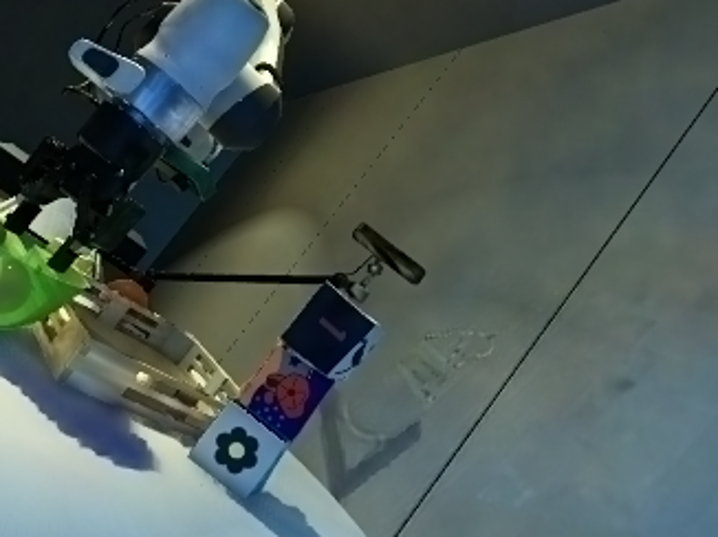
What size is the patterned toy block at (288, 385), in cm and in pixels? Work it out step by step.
Physical size ≈ 7.8 cm
Edge pixels: (263, 420), (307, 361)
Size in pixels = √((307 − 263)² + (420 − 361)²) = 74 px
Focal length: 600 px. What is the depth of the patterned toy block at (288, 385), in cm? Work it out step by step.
Depth = focal length × physical size ÷ size in pixels = 600 × 7.8 ÷ 74 = 63.2 cm
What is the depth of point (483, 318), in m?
1.415
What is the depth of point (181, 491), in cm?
54.7
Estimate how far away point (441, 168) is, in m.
2.088
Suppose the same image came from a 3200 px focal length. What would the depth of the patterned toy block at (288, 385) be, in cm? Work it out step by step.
Depth = focal length × physical size ÷ size in pixels = 3200 × 7.8 ÷ 74 = 337.3 cm
